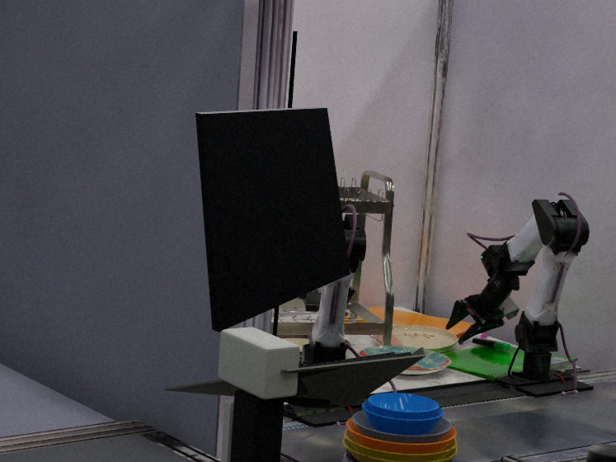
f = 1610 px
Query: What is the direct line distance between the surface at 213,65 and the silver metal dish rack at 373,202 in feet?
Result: 3.3
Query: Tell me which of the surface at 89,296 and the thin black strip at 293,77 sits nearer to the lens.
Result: thin black strip at 293,77
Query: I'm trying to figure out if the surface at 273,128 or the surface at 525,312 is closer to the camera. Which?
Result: surface at 273,128
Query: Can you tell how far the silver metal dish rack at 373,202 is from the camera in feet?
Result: 12.7
